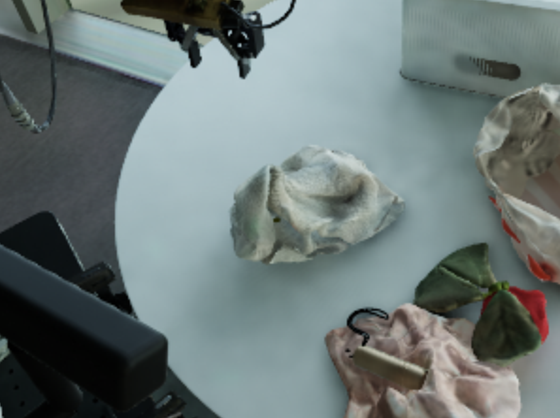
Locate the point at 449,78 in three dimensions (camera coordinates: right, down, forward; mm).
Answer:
(260, -201, 1159)

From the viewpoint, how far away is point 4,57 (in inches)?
108.35

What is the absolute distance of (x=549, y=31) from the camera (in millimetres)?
1025

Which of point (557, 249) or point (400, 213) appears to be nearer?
point (557, 249)

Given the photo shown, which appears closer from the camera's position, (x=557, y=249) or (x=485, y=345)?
(x=485, y=345)

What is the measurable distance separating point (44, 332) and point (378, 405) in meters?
0.527

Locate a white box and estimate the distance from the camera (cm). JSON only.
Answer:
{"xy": [487, 10], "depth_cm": 104.7}

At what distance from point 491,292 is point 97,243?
143.2 cm

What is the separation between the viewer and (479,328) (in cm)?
83.6

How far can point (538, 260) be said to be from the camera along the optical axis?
0.915 metres

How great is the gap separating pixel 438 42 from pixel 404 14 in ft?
0.216

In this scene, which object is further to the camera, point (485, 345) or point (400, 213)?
point (400, 213)

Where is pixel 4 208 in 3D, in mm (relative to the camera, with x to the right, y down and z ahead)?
(-804, -6, 2243)

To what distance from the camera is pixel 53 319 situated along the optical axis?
0.366 m

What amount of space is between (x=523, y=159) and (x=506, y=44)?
0.167 m

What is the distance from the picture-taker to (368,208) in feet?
3.157

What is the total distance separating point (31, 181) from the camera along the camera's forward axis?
7.537ft

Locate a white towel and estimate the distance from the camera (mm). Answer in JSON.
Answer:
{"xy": [329, 183], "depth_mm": 982}

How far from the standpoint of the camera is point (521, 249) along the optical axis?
943 millimetres
